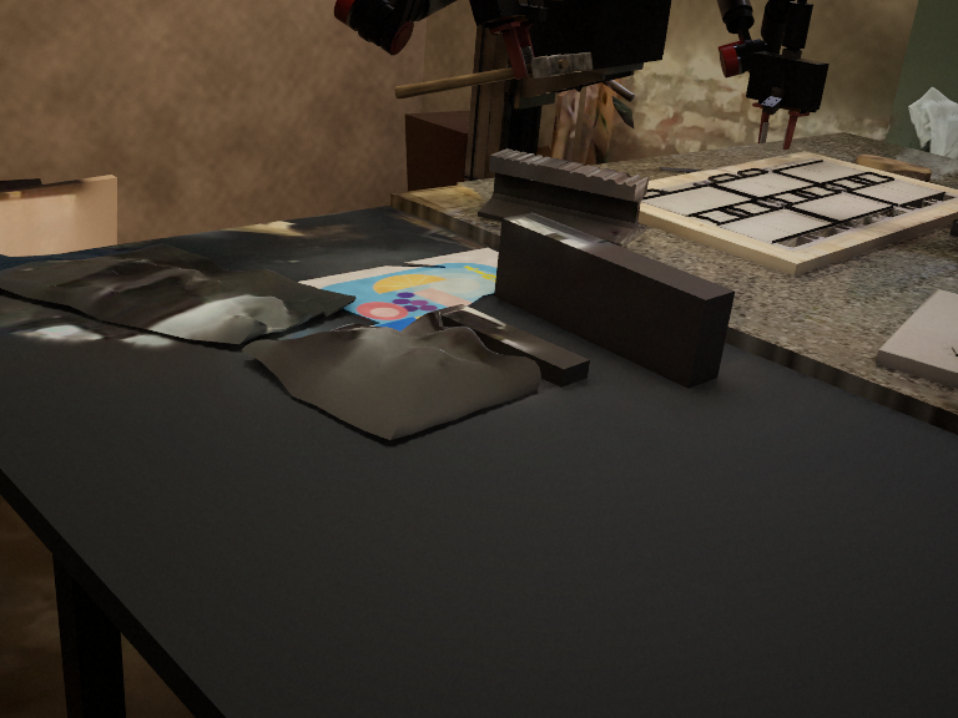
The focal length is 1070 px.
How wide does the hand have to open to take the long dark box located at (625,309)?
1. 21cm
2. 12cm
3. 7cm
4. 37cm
2
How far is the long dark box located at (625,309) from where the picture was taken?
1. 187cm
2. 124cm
2
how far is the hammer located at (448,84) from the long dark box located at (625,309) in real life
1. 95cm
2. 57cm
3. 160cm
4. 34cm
2
